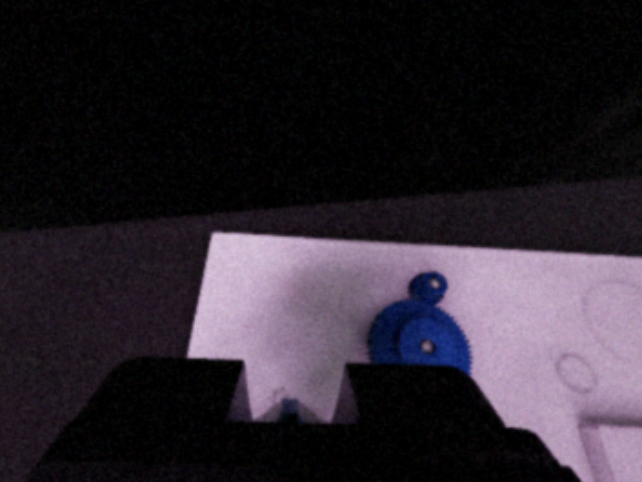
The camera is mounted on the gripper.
[INFO] camera-to-spot at (453, 241) distance (millimetres): 246
[INFO] d(the spot at (453, 241), the blue small gear near (421, 290)) (millimetres): 67
[INFO] lens-to-blue small gear near (421, 290) distance (millimetres): 202
[INFO] greater camera distance (the spot at (455, 390), the spot at (570, 284)): spot at (570, 284)
